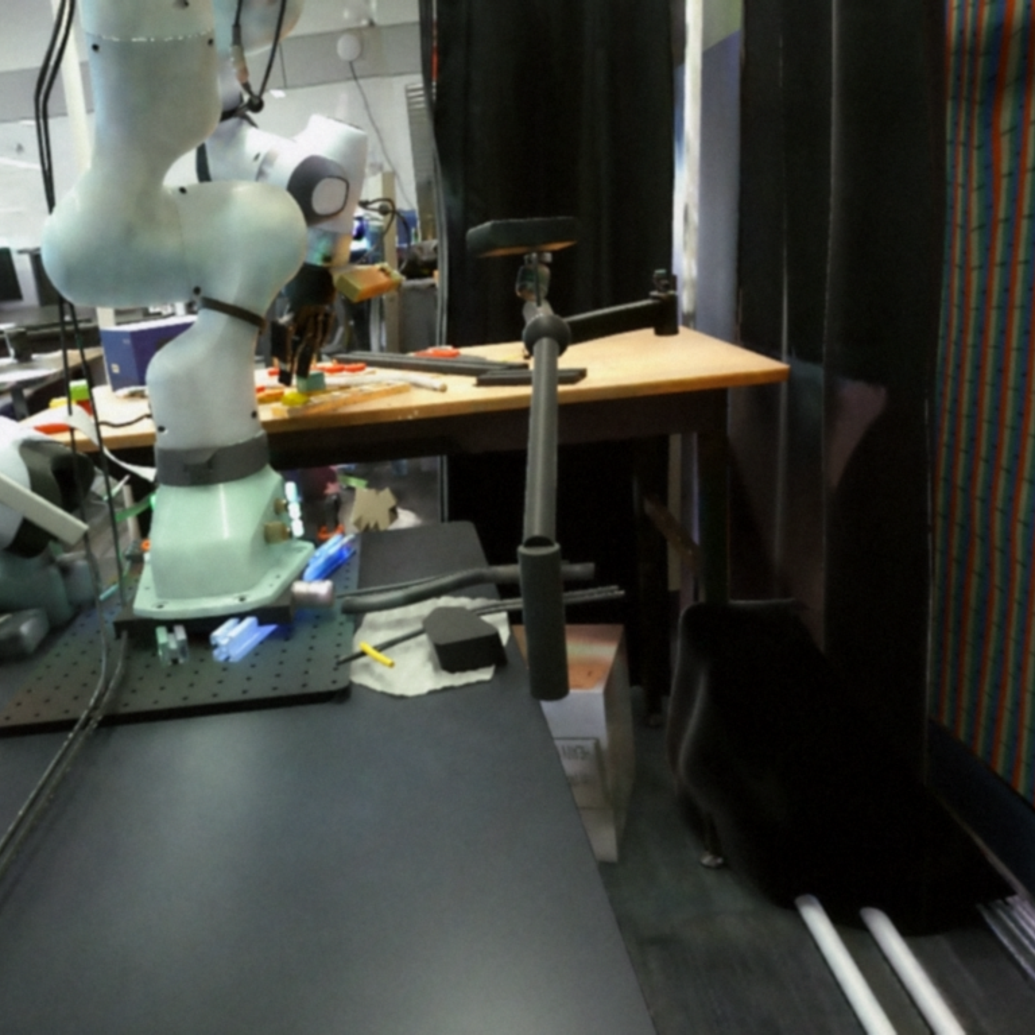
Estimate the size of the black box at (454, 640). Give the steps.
Real size ≈ 5.9 cm
Opposite edges: (430, 649), (495, 627)
Size in the image = sqrt((495 - 430)^2 + (649 - 627)^2) = 69 px
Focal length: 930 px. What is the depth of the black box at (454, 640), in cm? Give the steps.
Depth = focal length * real size / size in the image = 930 * 5.9 / 69 = 79.5 cm
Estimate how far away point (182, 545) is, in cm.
87.9
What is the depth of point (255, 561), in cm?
89.5
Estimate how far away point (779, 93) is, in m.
1.50
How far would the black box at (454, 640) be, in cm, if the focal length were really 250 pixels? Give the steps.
Depth = focal length * real size / size in the image = 250 * 5.9 / 69 = 21.4 cm
